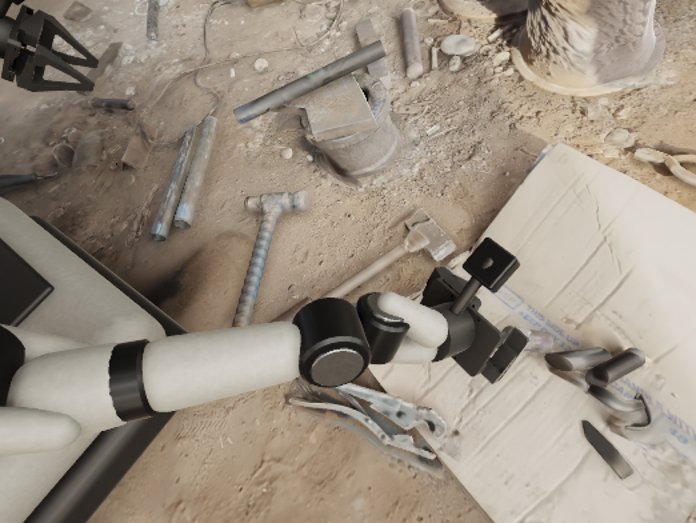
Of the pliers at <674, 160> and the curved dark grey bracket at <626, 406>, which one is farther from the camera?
The pliers
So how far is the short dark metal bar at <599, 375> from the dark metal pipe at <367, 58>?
Around 59.0 cm
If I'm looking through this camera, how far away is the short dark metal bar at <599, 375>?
Around 48.2 cm
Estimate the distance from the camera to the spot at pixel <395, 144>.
Around 78.5 cm
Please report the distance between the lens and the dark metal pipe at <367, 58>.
Around 72.8 cm
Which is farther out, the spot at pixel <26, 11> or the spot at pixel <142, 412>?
The spot at pixel <26, 11>
